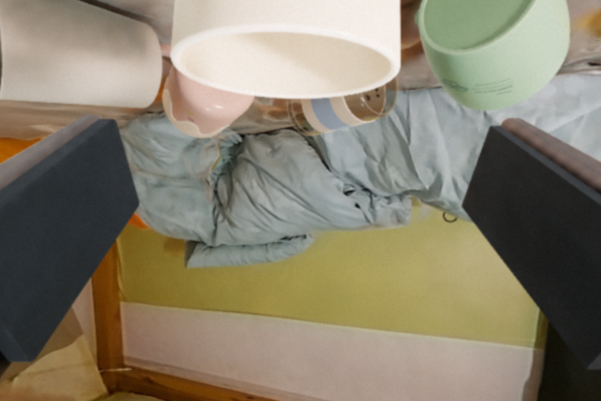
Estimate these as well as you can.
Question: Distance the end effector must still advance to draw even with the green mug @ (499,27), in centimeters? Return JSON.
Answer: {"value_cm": 16.9}

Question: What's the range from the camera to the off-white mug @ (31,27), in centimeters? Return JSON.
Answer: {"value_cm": 22.0}

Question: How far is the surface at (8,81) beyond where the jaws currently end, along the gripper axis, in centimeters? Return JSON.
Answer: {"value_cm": 16.6}

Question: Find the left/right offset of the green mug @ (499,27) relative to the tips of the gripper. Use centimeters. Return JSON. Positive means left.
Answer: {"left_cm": -12.7}

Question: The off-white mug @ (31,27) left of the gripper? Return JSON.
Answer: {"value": true}

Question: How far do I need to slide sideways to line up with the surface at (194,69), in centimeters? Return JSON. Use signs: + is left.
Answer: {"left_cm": 4.0}

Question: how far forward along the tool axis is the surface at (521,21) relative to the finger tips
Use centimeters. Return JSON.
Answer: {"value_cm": 16.2}

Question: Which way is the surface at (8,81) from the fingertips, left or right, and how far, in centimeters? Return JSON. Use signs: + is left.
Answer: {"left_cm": 19.0}

